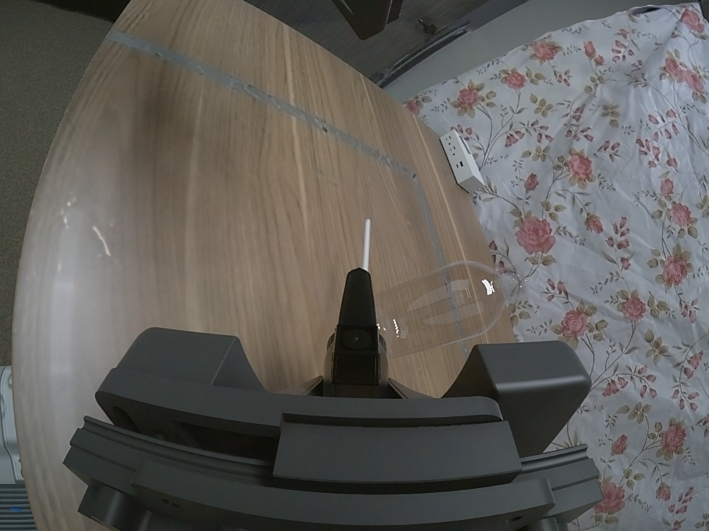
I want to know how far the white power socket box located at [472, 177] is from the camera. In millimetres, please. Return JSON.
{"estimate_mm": 649}
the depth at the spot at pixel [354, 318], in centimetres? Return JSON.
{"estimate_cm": 13.2}
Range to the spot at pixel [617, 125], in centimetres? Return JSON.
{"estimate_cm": 49.1}
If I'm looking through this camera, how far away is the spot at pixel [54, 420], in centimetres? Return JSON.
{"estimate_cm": 9.8}
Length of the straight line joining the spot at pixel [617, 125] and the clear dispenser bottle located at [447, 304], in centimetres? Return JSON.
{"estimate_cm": 63.8}
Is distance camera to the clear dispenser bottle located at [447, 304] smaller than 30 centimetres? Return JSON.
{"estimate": true}
